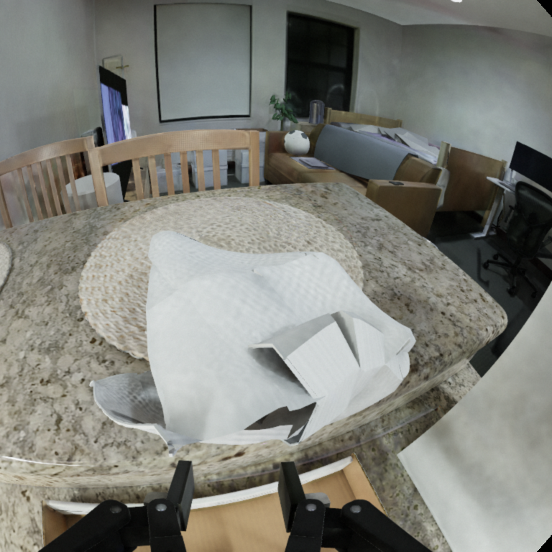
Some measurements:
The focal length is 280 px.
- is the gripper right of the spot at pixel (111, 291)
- Yes.
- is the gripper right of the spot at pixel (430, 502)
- No.
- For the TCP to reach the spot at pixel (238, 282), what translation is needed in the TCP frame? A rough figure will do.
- Right by 0 in; up by 4 in; forward by 1 in.
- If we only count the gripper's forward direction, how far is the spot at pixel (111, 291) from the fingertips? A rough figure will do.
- 7 in.
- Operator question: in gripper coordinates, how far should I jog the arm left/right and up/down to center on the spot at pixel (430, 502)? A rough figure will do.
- Right by 9 in; down by 5 in.
